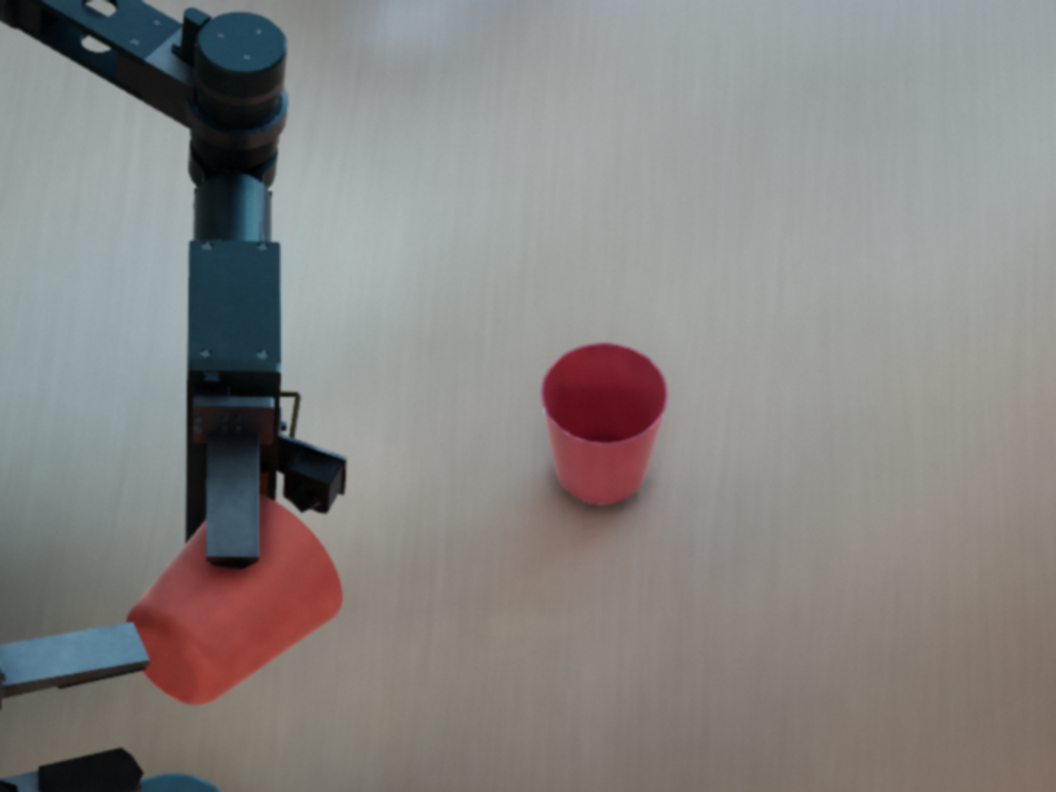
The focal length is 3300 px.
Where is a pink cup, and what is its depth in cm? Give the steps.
Location: (585, 385)
Edges: (594, 342), (625, 498)
Size in pixels = sqrt((625 - 594)^2 + (498 - 342)^2) = 159 px
Real size: about 9.9 cm
Depth = focal length * real size / size in pixels = 3300 * 9.9 / 159 = 205.5 cm
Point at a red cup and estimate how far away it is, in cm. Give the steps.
Location: (209, 615)
Edges: (186, 542), (270, 662)
Size in pixels = sqrt((270 - 186)^2 + (662 - 542)^2) = 146 px
Real size: about 6.8 cm
Depth = focal length * real size / size in pixels = 3300 * 6.8 / 146 = 153.7 cm
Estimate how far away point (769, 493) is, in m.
2.06
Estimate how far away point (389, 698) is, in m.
1.99
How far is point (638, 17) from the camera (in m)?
2.28
